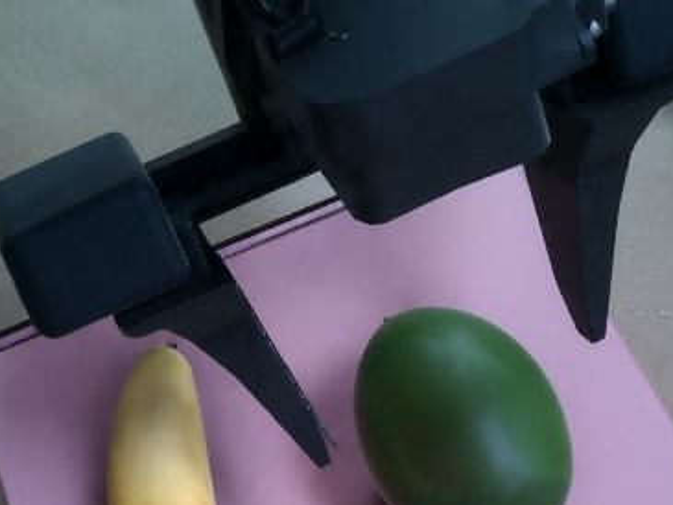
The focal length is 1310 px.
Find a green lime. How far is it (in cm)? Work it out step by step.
Pixel: (472, 404)
Opposite edges: (356, 433), (569, 433)
Size in pixels = 569 - 356 = 213 px
True size ~ 6.0 cm
Depth = focal length * true size / size in pixels = 1310 * 6.0 / 213 = 36.9 cm
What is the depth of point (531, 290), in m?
0.434
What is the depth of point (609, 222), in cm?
34.2
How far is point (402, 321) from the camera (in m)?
0.379
